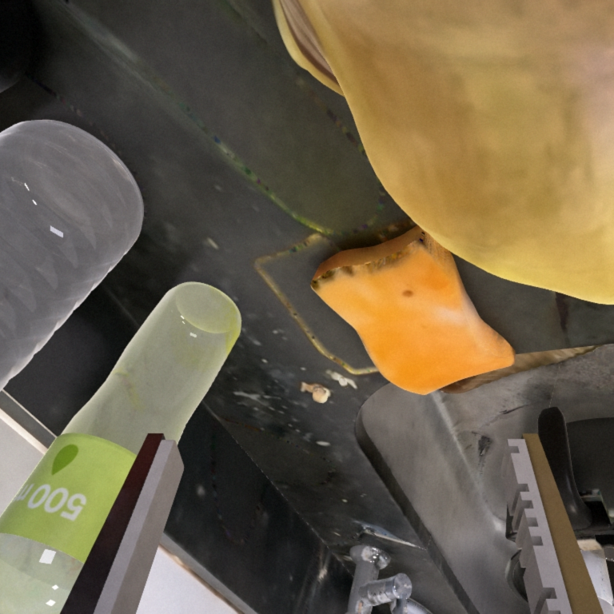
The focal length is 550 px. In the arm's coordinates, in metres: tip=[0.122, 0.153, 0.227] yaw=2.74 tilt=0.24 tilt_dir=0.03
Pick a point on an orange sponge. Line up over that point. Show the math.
Orange sponge: pixel (383, 293)
Where the gripper would land: (444, 128)
Error right in the image ~ -0.023 m
Error up in the image ~ -0.089 m
Image right, in the arm's axes = (cos(yaw), sin(yaw)) = (cos(2.74), sin(2.74)) = (-0.920, 0.391)
Image up, in the arm's axes = (-sin(yaw), cos(yaw)) = (-0.391, -0.920)
Move = error right * image right + error up * image up = -0.023 * (-0.920, 0.391) + (-0.089) * (-0.391, -0.920) = (0.056, 0.073) m
Target = tip + move = (0.122, 0.153) + (0.056, 0.073) = (0.178, 0.226) m
Distance to move = sqrt(0.056**2 + 0.073**2) = 0.092 m
Lined up before the move (within 0.02 m)? 0.092 >= 0.02, so no
